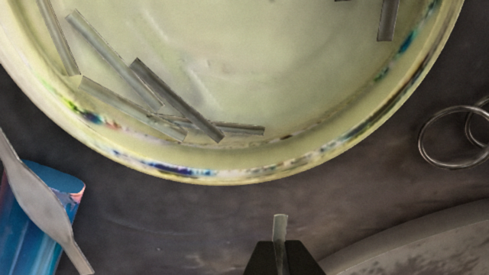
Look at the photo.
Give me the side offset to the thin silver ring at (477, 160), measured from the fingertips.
Roughly 6.3 centimeters to the right for the thin silver ring at (477, 160).
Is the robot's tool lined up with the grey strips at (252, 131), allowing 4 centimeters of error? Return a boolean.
true
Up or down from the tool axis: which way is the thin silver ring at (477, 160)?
In the gripper's own frame, pointing straight at the thin silver ring at (477, 160) requires the gripper to move up.
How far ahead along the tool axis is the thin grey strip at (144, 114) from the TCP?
2.7 centimeters from the fingertips.
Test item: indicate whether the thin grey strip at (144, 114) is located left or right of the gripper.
I'm going with left.
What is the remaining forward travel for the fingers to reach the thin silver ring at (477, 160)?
Something like 2.7 centimeters.
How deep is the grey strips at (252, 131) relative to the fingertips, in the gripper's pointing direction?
The grey strips at (252, 131) is 2.7 centimeters ahead.
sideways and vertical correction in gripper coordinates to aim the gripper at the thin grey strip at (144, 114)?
To center the thin grey strip at (144, 114) on the tool axis, the gripper moves 3.6 centimeters to the left and 2.7 centimeters up.
